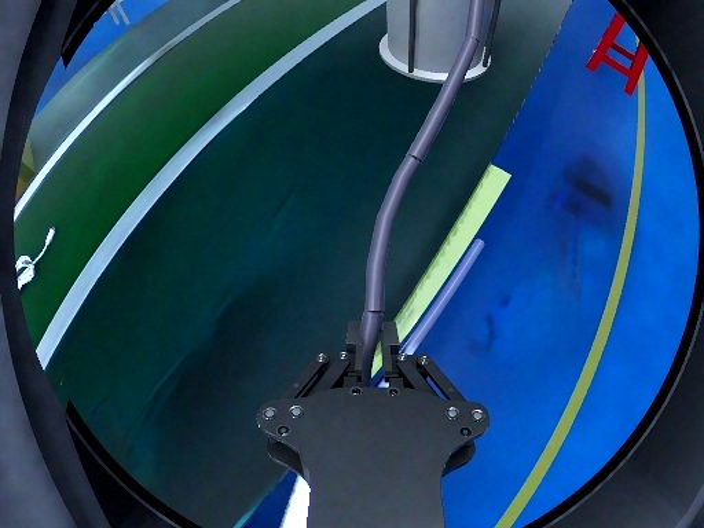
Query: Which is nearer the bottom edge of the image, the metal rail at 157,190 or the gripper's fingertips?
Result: The gripper's fingertips are closer to the bottom edge than the metal rail at 157,190.
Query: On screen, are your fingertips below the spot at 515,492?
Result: No.
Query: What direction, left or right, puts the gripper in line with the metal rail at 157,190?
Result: Left, that's it.
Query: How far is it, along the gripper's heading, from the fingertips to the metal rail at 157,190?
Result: Around 218 mm to go.
